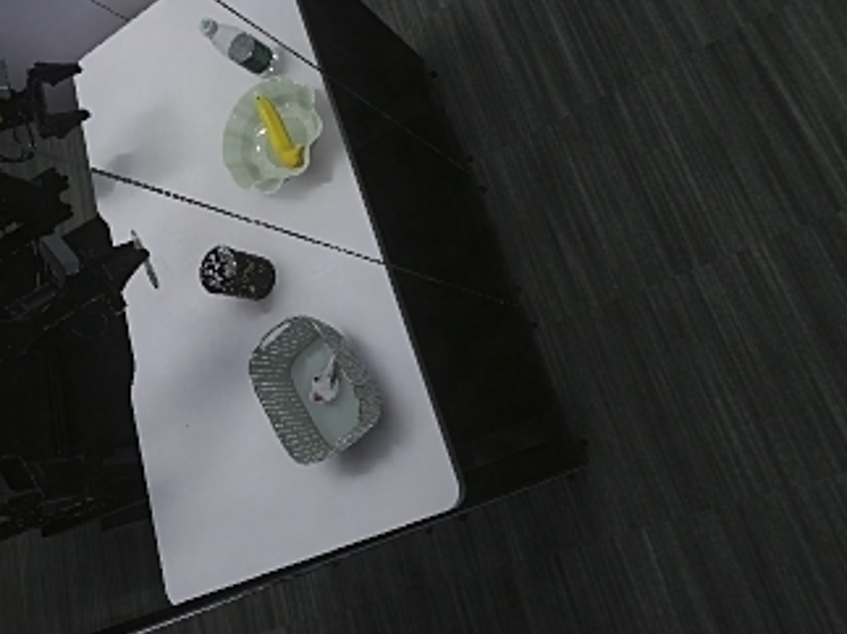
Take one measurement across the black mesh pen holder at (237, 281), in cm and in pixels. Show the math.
True size ≈ 12.6 cm
Edge pixels: (202, 266), (275, 280)
Apparent size = √((275 - 202)² + (280 - 266)²) = 74 px
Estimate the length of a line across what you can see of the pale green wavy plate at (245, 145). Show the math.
True size ≈ 21.2 cm
Edge pixels: (244, 189), (296, 83)
Apparent size = √((296 - 244)² + (189 - 83)²) = 118 px
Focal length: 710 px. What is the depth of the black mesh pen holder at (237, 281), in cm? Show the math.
Distance = focal length · true size / apparent size = 710 · 12.6 / 74 = 120.9 cm
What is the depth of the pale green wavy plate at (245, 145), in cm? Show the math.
Distance = focal length · true size / apparent size = 710 · 21.2 / 118 = 127.6 cm
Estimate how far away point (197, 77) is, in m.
1.459
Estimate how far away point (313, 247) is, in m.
1.244
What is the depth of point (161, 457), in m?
1.305
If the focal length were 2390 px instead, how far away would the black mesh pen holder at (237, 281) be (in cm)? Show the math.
Distance = focal length · true size / apparent size = 2390 · 12.6 / 74 = 406.9 cm
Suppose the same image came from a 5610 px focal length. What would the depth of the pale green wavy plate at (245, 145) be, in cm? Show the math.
Distance = focal length · true size / apparent size = 5610 · 21.2 / 118 = 1007.9 cm
